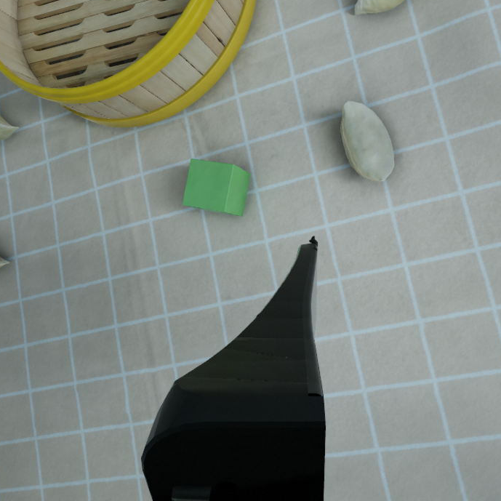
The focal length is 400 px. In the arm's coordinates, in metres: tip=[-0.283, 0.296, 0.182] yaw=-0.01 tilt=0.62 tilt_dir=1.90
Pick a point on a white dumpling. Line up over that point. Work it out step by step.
White dumpling: at (374, 143)
Spot straight below the gripper: (419, 262)
Gap right in the image ≈ -0.027 m
Gap up in the image ≈ 0.081 m
Image right, in the arm's axes = (cos(yaw), sin(yaw)) = (cos(-0.01), sin(-0.01)) = (1.000, -0.010)
Image up, in the arm's axes = (-sin(yaw), cos(yaw)) = (0.010, 1.000)
Move = gap right · image right + gap up · image up = -0.027 · (1.000, -0.010) + 0.081 · (0.010, 1.000) = (-0.026, 0.081) m
Goal = tip + move = (-0.283, 0.296) + (-0.026, 0.081) = (-0.309, 0.377) m
Length of the move = √((-0.026)² + 0.081²) = 0.085 m
Already lined up (within 0.02 m)? 0.085 ≥ 0.02, so no
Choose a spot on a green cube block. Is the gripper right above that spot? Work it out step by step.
Green cube block: at (220, 184)
Spot straight below the gripper: (419, 262)
Gap right in the image ≈ -0.134 m
Gap up in the image ≈ 0.055 m
Image right, in the arm's axes = (cos(yaw), sin(yaw)) = (cos(-0.01), sin(-0.01)) = (1.000, -0.010)
Image up, in the arm's axes = (-sin(yaw), cos(yaw)) = (0.010, 1.000)
Move = gap right · image right + gap up · image up = -0.134 · (1.000, -0.010) + 0.055 · (0.010, 1.000) = (-0.133, 0.056) m
Goal = tip + move = (-0.283, 0.296) + (-0.133, 0.056) = (-0.416, 0.352) m
Length of the move = √((-0.133)² + 0.056²) = 0.144 m
Lined up (within 0.02 m)? 0.144 ≥ 0.02, so no
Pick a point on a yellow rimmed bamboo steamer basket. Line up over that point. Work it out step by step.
Yellow rimmed bamboo steamer basket: at (151, 86)
Spot straight below the gripper: (419, 262)
Gap right in the image ≈ -0.185 m
Gap up in the image ≈ 0.128 m
Image right, in the arm's axes = (cos(yaw), sin(yaw)) = (cos(-0.01), sin(-0.01)) = (1.000, -0.010)
Image up, in the arm's axes = (-sin(yaw), cos(yaw)) = (0.010, 1.000)
Move = gap right · image right + gap up · image up = -0.185 · (1.000, -0.010) + 0.128 · (0.010, 1.000) = (-0.184, 0.130) m
Goal = tip + move = (-0.283, 0.296) + (-0.184, 0.130) = (-0.467, 0.426) m
Length of the move = √((-0.184)² + 0.130²) = 0.225 m
Already lined up (within 0.02 m)? 0.225 ≥ 0.02, so no
